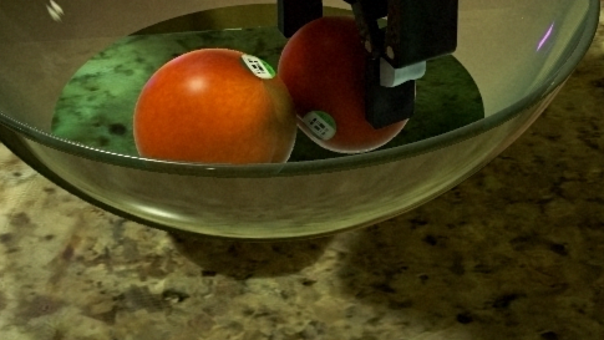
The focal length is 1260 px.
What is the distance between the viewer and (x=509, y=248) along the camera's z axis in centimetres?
55.2

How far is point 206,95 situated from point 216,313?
0.091m

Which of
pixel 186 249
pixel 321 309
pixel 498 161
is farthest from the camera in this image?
pixel 498 161

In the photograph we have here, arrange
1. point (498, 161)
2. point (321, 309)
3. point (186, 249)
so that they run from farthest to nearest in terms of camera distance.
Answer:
point (498, 161) → point (186, 249) → point (321, 309)

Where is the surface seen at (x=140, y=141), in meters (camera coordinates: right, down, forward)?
(-0.070, -0.012, 0.543)

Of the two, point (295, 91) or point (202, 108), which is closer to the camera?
point (202, 108)

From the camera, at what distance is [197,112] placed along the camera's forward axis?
0.526 metres

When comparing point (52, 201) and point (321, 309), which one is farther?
point (52, 201)

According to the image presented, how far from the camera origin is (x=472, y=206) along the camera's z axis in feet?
1.894

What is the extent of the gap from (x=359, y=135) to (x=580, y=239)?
0.356 ft

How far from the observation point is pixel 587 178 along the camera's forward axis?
1.944 feet

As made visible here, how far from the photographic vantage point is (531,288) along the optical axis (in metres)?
0.530

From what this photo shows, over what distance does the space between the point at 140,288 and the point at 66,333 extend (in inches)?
1.50

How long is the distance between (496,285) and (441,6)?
0.123 m

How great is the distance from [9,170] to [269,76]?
0.146 meters

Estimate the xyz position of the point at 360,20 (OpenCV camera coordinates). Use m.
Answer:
(0.024, -0.062, 0.520)

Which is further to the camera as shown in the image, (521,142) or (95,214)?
(521,142)

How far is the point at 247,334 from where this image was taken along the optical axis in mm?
511

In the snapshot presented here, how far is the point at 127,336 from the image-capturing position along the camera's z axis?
1.679 feet

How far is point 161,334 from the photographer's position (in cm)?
51.2

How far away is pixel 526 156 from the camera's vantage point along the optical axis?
608 mm

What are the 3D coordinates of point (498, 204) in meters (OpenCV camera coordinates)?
(0.090, 0.016, 0.578)

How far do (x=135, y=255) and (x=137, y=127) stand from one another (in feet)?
0.186
